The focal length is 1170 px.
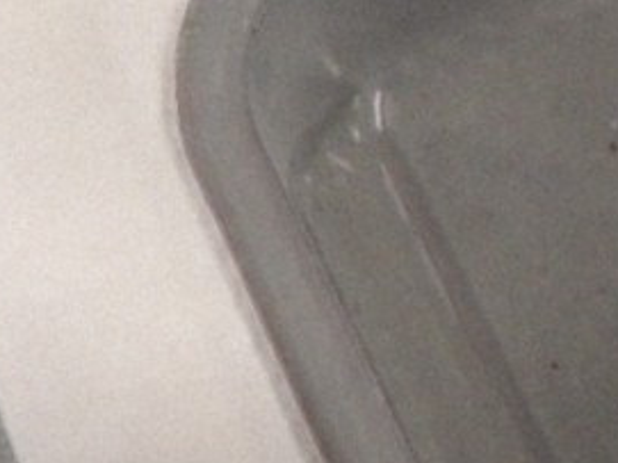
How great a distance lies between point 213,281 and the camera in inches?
8.23

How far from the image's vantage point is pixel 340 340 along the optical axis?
7.86 inches

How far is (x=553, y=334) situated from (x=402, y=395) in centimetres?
3.6

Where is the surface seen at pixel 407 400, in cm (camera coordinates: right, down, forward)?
(2.2, 3.8, 26.5)

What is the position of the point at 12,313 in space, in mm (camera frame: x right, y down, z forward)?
(-54, 15, 211)

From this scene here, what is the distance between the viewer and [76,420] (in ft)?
0.67

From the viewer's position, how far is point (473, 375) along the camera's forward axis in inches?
10.45

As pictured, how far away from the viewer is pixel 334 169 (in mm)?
280

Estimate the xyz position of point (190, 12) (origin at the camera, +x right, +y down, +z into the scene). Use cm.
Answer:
(-2.2, -4.0, 21.7)

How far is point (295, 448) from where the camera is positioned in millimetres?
201

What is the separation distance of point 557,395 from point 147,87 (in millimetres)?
114

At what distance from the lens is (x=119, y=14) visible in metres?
0.22

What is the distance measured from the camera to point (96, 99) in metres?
0.22

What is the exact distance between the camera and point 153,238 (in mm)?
212
